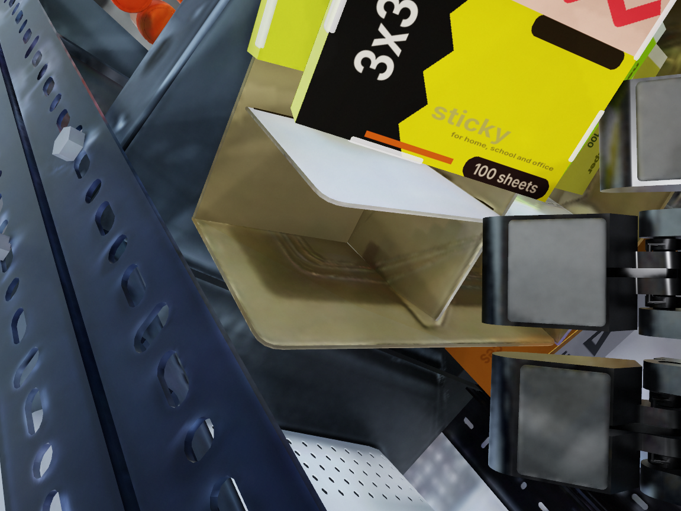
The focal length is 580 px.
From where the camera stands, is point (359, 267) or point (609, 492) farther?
point (359, 267)

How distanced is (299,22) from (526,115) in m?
0.10

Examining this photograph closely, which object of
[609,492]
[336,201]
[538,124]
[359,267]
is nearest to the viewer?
[609,492]

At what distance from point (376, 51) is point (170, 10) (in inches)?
14.58

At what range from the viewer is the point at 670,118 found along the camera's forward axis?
150 mm

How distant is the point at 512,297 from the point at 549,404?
0.03 m

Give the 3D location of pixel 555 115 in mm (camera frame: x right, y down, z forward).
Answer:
(57, -37, 155)

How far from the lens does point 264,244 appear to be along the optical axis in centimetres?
26.4

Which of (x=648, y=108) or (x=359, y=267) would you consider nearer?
(x=648, y=108)

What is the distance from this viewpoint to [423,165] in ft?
0.89

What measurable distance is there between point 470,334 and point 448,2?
6.76 inches

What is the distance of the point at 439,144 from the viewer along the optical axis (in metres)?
0.15

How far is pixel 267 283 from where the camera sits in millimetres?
238

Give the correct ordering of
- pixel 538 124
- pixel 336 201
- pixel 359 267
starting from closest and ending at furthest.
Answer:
pixel 538 124
pixel 336 201
pixel 359 267

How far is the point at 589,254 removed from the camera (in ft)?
0.46

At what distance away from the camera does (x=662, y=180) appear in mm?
153

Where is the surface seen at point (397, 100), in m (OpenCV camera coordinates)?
(0.014, -0.038, 0.144)

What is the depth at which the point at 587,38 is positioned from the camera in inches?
5.67

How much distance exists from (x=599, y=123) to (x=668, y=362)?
67mm

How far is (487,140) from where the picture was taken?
15.5cm

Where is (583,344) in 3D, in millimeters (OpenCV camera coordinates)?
(164, 60, 394)

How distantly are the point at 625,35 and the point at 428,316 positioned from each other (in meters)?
0.16
